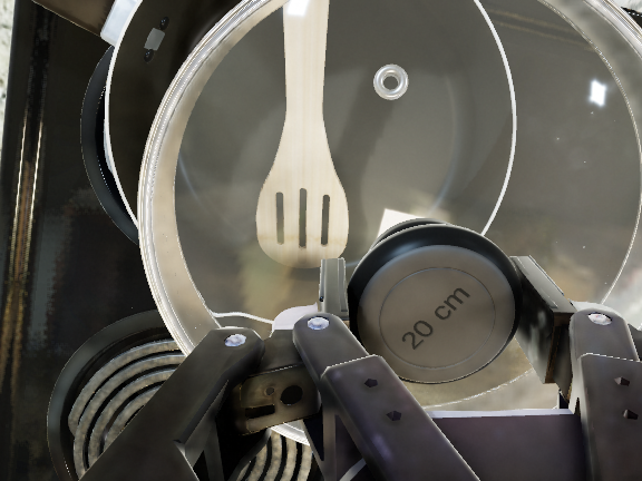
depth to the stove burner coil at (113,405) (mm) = 403
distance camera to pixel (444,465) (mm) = 73
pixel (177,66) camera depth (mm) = 334
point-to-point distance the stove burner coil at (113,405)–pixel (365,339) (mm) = 322
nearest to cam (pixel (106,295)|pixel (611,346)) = pixel (611,346)
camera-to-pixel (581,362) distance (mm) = 97
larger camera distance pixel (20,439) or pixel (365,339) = pixel (20,439)
